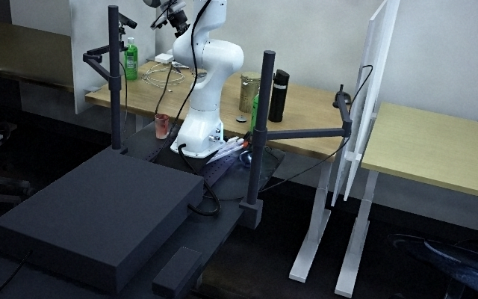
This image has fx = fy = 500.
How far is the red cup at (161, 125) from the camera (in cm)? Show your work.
Actual span ≈ 10.1 cm
Edges: (161, 113), (161, 138)
Apparent span = 138 − 113 = 25 px
Distance = focal length × actual span / apparent span = 500 × 10.1 / 25 = 202.0 cm
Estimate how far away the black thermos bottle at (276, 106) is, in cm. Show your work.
Actual span ≈ 17.5 cm
Edges: (274, 122), (280, 84)
Apparent span = √((280 − 274)² + (122 − 84)²) = 38 px
Distance = focal length × actual span / apparent span = 500 × 17.5 / 38 = 230.3 cm
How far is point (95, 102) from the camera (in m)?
2.310
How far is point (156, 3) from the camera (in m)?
1.976
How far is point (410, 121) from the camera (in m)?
2.394
